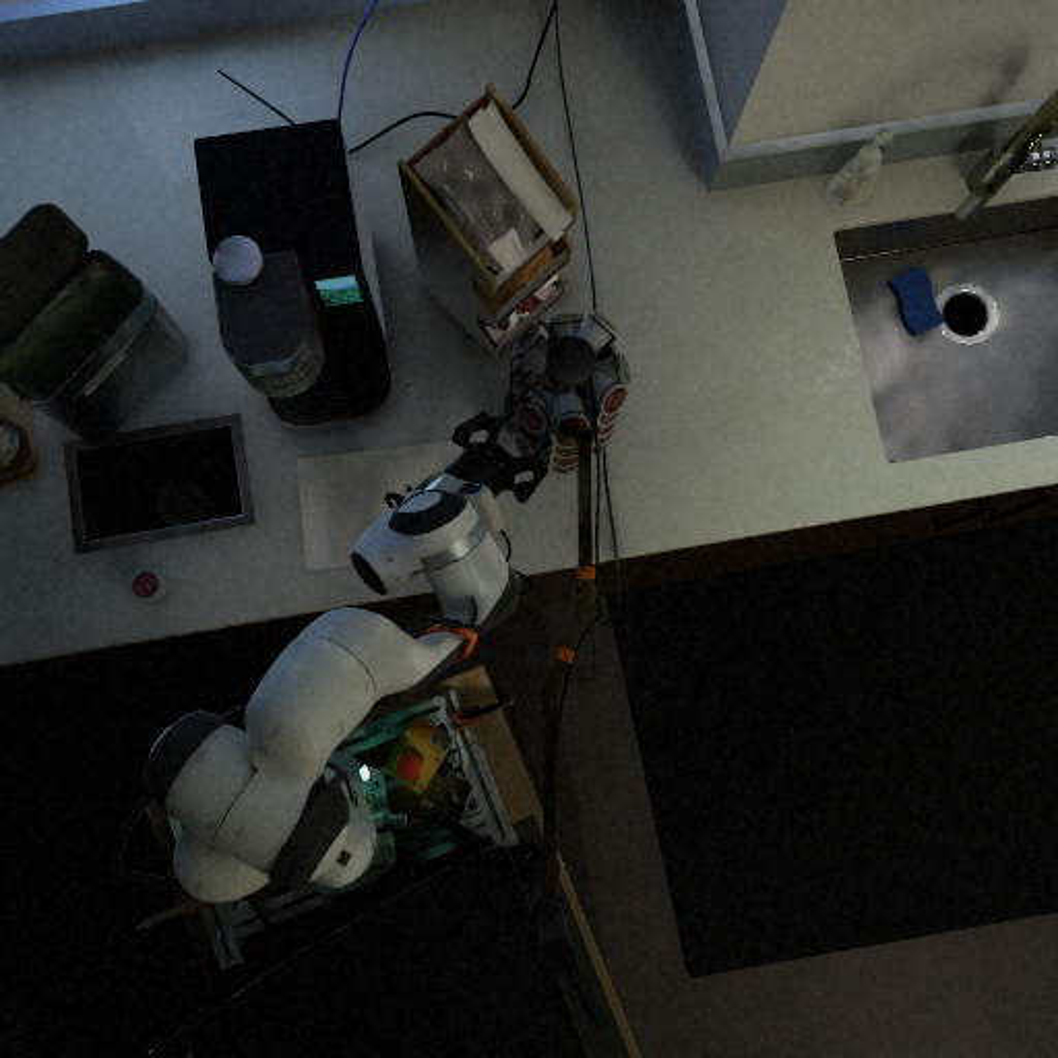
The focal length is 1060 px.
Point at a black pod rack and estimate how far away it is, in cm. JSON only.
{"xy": [561, 358], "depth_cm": 140.0}
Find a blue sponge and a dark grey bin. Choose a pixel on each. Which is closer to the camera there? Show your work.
Blue sponge: pixel (916, 300), depth ~ 195.0 cm
Dark grey bin: pixel (44, 327), depth ~ 157.2 cm
Compare the depths: 157.2 < 195.0
Answer: dark grey bin
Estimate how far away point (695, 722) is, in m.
2.515
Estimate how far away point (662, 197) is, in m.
1.809
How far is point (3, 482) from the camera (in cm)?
169.6
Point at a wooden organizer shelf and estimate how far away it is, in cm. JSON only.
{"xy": [434, 249], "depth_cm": 154.1}
